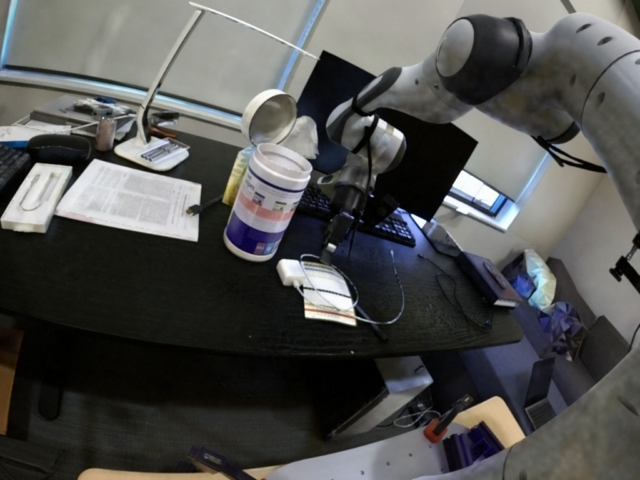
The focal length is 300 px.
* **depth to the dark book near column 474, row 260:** 98 cm
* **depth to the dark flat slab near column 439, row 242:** 108 cm
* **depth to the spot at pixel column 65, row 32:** 66 cm
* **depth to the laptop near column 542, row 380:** 100 cm
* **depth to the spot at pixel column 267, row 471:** 25 cm
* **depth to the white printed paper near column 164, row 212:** 55 cm
